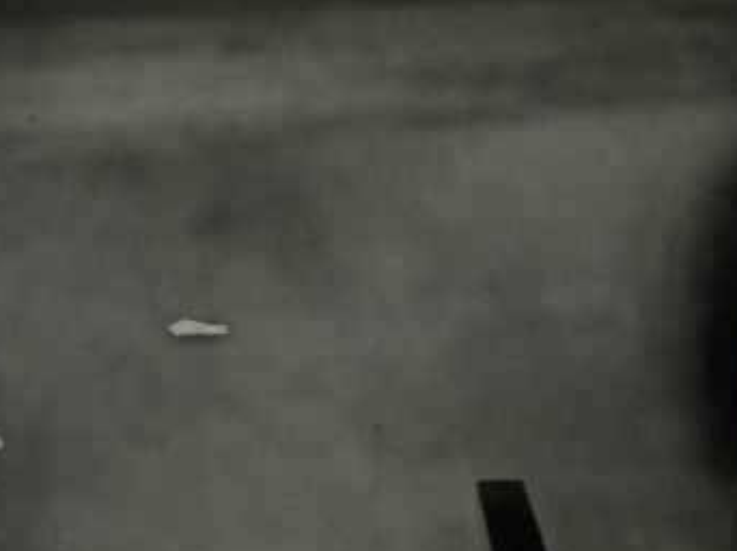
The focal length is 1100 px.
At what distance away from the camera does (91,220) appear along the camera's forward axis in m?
0.319

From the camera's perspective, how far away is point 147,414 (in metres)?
0.334

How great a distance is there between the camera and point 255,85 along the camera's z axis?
31.6 cm

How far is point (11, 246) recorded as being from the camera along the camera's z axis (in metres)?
0.316

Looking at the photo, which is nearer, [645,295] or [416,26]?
[416,26]

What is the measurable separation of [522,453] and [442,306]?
58 millimetres

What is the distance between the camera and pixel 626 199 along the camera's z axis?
1.157 ft

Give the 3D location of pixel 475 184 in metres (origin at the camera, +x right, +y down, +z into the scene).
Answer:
(0.033, -0.029, 0.341)

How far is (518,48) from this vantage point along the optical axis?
1.072ft

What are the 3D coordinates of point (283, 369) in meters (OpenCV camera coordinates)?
(-0.026, 0.029, 0.340)

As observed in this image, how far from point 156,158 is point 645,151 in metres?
0.154

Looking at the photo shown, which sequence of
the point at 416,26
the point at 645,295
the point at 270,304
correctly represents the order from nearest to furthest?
the point at 416,26
the point at 270,304
the point at 645,295

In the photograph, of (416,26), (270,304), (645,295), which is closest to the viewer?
(416,26)

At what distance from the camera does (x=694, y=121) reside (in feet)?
1.155

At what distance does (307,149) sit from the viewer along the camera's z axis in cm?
32.8

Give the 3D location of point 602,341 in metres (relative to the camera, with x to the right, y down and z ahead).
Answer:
(0.077, 0.022, 0.361)

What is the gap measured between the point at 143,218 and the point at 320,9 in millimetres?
80

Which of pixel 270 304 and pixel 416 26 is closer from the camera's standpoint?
pixel 416 26

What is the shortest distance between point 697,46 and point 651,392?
115 millimetres

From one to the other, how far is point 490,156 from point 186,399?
12.0 centimetres

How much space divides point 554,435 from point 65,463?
15.6 centimetres

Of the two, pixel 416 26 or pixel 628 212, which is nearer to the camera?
pixel 416 26

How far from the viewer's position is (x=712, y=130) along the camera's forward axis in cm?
35.4
